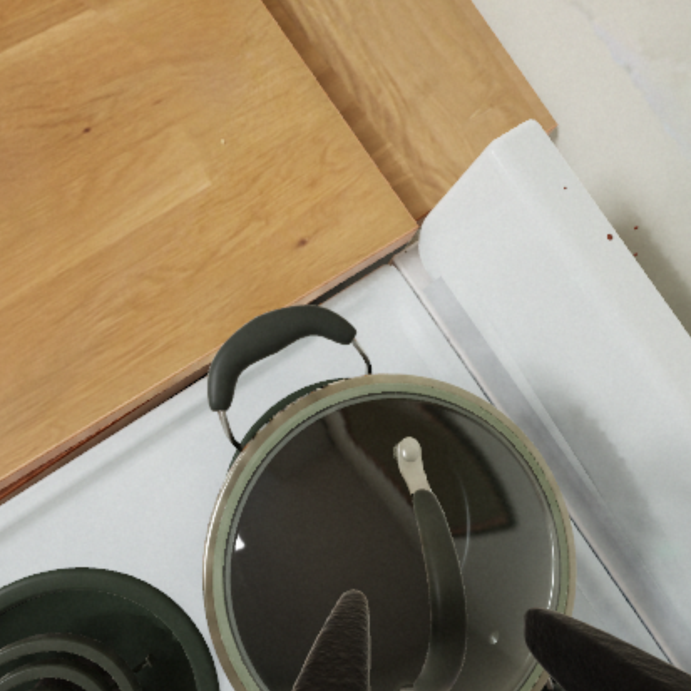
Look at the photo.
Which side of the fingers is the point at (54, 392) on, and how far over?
20.9 cm to the left
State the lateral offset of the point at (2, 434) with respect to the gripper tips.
23.8 cm to the left
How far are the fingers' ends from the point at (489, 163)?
~23.8 cm
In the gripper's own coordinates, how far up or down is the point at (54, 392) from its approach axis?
7.3 cm up
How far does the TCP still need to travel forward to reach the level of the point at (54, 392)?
~14.0 cm
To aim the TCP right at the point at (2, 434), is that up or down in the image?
up
